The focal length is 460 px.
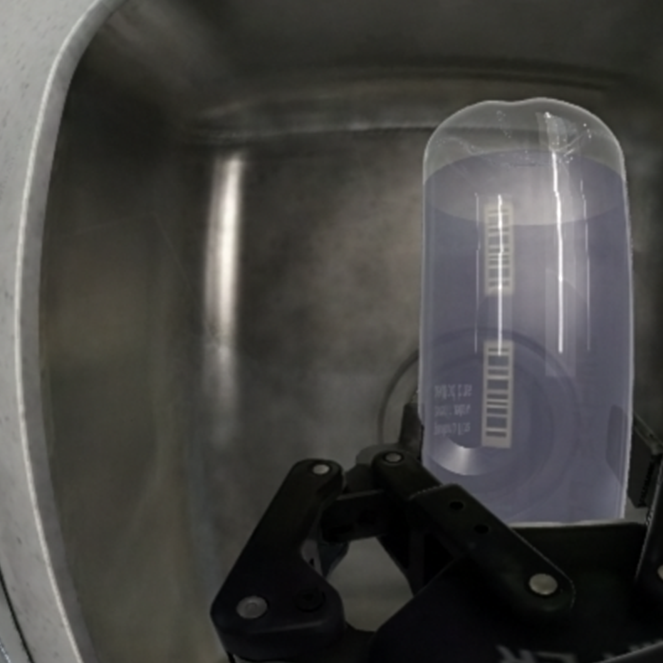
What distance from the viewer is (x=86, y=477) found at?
0.559 feet

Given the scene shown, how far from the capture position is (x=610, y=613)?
0.195 feet

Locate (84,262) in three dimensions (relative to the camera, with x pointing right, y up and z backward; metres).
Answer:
(-0.103, 0.029, -0.174)

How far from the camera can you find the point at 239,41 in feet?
0.634

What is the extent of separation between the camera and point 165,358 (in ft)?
0.793

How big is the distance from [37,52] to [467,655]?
0.218 m

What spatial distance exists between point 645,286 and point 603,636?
0.223m

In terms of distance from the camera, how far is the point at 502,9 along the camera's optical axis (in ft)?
0.501

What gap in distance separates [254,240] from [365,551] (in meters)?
0.195

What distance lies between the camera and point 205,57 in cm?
20.2

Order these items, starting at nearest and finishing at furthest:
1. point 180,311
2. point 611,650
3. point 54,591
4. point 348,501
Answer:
point 611,650 < point 348,501 < point 54,591 < point 180,311

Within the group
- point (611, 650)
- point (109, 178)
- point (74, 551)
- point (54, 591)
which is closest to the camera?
point (611, 650)

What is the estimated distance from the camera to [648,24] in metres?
0.133

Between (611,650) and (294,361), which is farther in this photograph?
(294,361)

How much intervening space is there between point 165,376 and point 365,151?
16.6 cm

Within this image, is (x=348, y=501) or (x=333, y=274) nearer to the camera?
(x=348, y=501)

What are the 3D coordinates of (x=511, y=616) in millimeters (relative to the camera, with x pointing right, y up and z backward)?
(28, -48, -63)

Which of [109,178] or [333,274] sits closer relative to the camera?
[109,178]

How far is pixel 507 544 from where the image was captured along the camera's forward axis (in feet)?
0.244

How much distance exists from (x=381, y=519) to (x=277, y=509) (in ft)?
0.103

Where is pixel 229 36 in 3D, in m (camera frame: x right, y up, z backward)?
(-0.054, 0.139, -0.188)

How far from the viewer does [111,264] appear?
0.193 meters

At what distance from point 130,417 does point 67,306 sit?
0.066 metres
